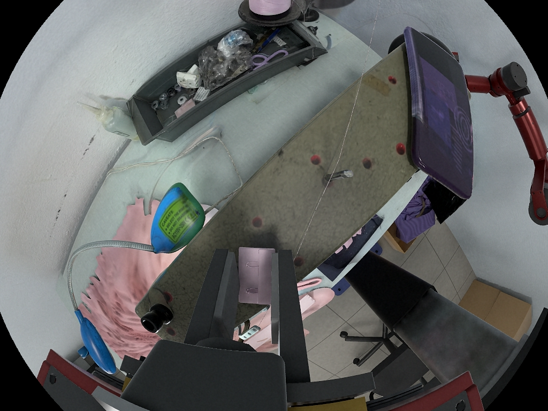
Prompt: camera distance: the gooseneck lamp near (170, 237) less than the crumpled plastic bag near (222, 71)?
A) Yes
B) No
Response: A

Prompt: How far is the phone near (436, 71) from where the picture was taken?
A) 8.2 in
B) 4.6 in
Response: B

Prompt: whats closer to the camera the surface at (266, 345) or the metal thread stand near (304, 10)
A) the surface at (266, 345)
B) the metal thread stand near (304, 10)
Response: B

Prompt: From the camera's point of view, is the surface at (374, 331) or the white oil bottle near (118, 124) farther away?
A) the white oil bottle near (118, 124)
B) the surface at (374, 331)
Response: B

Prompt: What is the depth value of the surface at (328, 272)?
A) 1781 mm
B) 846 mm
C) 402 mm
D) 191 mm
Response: C

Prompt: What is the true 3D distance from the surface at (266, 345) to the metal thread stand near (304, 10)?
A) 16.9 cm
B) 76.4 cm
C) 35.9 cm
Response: B

